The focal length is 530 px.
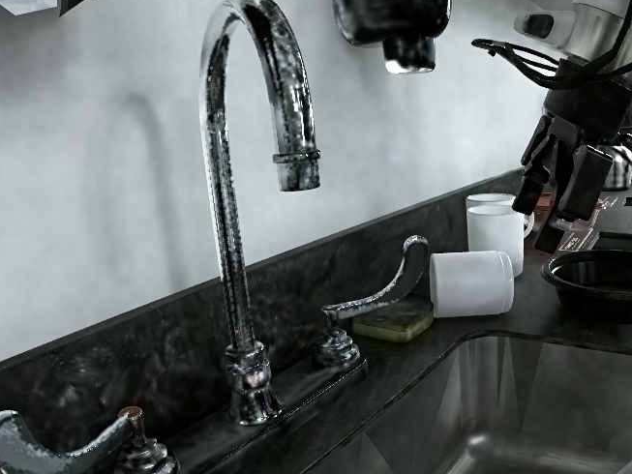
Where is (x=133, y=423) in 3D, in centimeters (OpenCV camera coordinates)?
(-11.1, 11.1, 29.2)

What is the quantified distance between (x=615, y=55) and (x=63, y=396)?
1.394ft

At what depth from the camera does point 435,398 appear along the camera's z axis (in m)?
0.474

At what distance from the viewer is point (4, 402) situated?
28.4cm

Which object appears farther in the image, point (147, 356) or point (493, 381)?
point (493, 381)

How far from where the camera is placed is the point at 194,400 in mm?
410

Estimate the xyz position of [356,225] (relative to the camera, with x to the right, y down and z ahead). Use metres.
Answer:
(0.046, -0.013, 0.600)

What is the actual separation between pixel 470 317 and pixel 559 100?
10.17 inches

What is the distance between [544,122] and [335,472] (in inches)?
15.12

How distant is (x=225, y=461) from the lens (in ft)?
1.070

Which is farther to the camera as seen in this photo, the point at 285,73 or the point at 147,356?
the point at 147,356

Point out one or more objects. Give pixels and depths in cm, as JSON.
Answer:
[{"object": "white mug", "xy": [468, 293], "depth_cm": 53.3}, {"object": "tap spout", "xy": [218, 40], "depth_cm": 29.0}, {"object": "tap handle", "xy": [22, 454], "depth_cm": 21.3}]

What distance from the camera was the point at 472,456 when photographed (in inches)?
20.80

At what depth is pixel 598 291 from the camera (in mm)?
475

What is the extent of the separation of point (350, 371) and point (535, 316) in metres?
0.239

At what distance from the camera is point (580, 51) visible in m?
0.387

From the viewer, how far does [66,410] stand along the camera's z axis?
1.048ft
